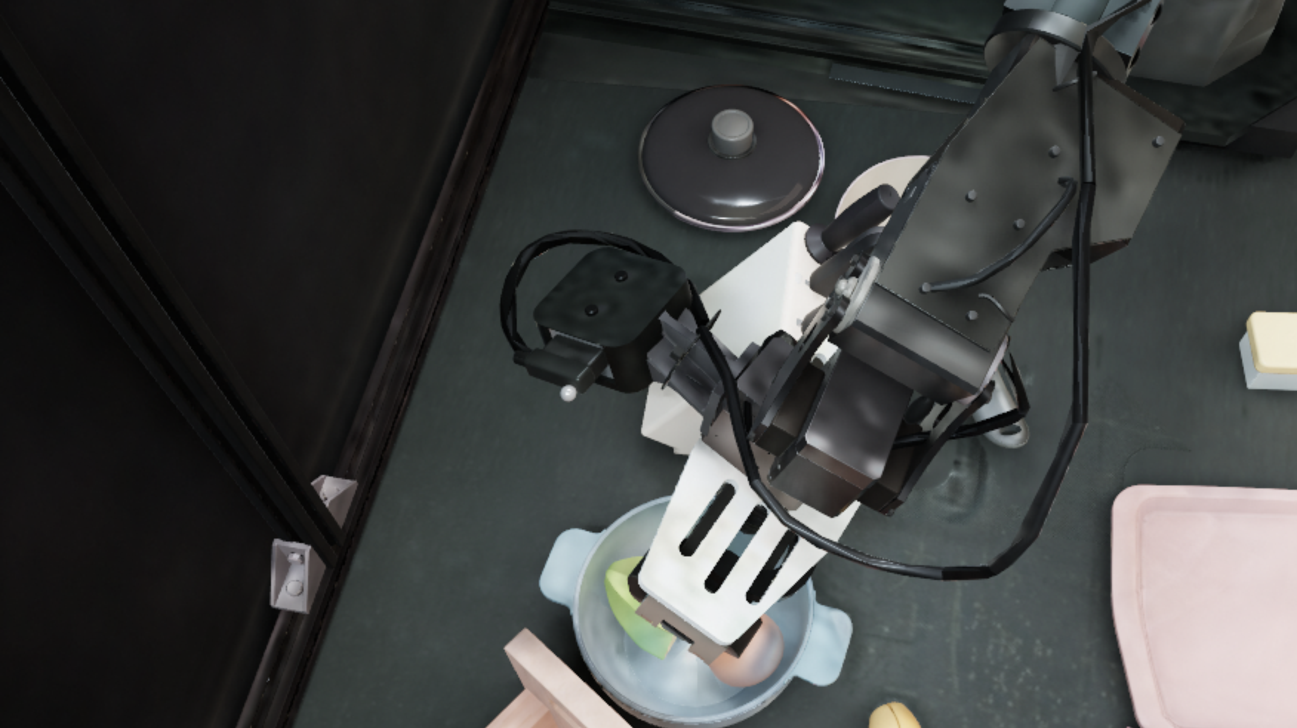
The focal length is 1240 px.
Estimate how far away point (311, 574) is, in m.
0.63
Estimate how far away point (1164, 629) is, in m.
0.67
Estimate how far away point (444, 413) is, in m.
0.72
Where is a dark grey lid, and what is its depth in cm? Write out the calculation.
Position in the image: (752, 178)
Endpoints: (638, 158), (824, 158)
Span in the image = 824 - 638 = 186 px
Real span ≈ 12.1 cm
Depth = focal length · real span / span in the image = 1240 · 12.1 / 186 = 80.7 cm
